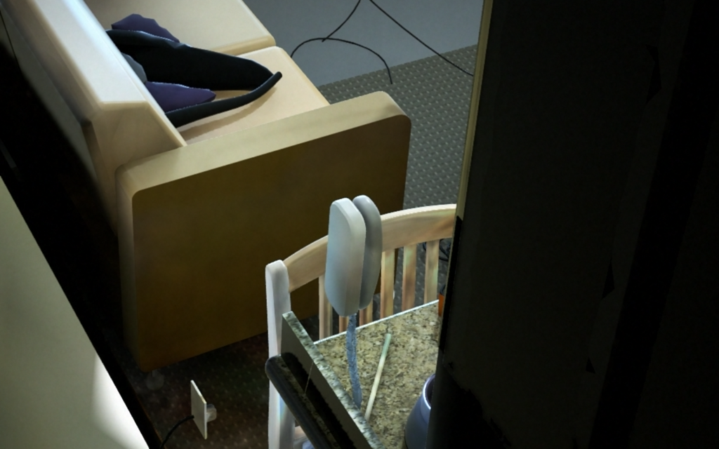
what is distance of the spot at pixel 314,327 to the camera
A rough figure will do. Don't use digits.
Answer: Fourteen feet
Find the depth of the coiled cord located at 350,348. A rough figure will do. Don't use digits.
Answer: Eight feet
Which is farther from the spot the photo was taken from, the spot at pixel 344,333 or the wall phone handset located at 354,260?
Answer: The spot at pixel 344,333
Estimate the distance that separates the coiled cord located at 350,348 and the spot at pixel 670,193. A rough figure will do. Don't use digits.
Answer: Three feet
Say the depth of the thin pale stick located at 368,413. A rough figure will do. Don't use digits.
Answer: Nine feet
